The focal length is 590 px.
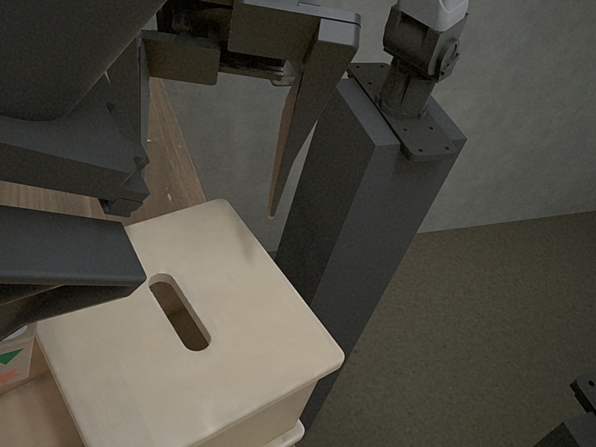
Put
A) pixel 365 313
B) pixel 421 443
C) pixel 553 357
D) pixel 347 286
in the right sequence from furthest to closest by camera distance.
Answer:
pixel 553 357 > pixel 421 443 > pixel 365 313 > pixel 347 286

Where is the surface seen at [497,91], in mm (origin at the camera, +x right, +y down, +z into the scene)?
(529, -352, 1559)

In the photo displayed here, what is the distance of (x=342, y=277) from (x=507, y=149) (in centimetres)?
106.7

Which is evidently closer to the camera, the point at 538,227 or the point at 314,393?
the point at 314,393

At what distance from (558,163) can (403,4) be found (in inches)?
57.76

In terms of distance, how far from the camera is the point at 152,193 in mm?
564

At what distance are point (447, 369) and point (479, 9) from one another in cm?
91.1

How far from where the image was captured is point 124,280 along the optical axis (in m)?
0.157

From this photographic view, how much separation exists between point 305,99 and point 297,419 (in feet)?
0.752

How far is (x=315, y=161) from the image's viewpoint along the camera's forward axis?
2.815 feet

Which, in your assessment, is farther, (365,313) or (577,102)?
(577,102)

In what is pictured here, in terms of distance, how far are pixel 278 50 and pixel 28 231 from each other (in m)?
0.201

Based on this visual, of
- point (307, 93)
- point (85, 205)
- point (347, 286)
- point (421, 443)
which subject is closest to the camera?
point (307, 93)

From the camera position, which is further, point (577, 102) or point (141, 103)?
point (577, 102)

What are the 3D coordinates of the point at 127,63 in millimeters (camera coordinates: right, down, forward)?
(-83, -78, 287)

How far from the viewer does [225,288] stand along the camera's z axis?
367 millimetres

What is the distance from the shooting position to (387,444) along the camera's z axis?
1.386 m

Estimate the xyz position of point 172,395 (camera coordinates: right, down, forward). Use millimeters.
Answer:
(-66, 91, 311)

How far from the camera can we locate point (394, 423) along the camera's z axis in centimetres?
142.9

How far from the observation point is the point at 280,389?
12.90 inches

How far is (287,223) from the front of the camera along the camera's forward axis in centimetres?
98.1

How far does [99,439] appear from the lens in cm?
28.7

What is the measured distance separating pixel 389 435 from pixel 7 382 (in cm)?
129.5
